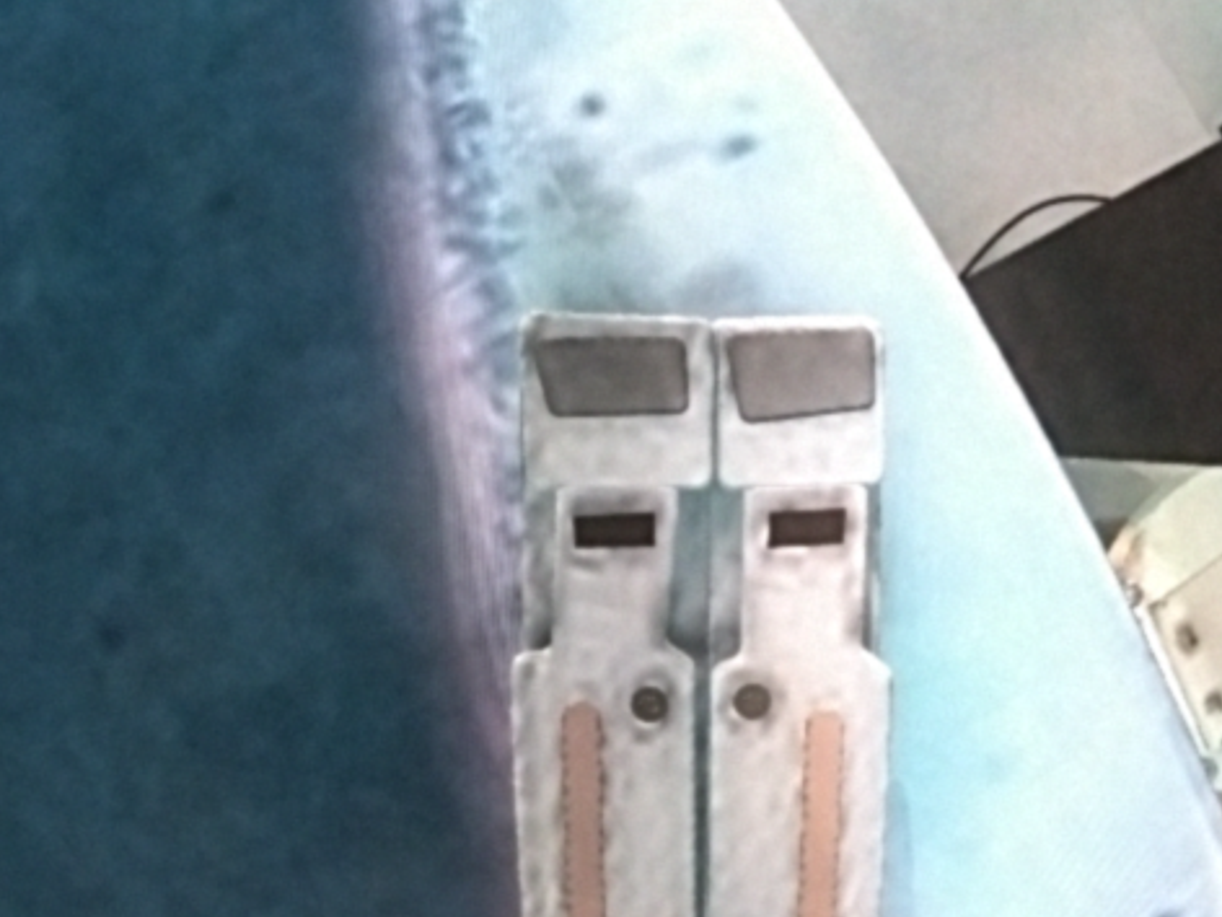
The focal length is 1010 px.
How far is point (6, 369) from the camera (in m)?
0.210
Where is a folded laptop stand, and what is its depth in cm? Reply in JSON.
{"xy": [765, 620], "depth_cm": 15.7}
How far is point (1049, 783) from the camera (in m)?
0.209
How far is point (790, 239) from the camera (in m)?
0.208
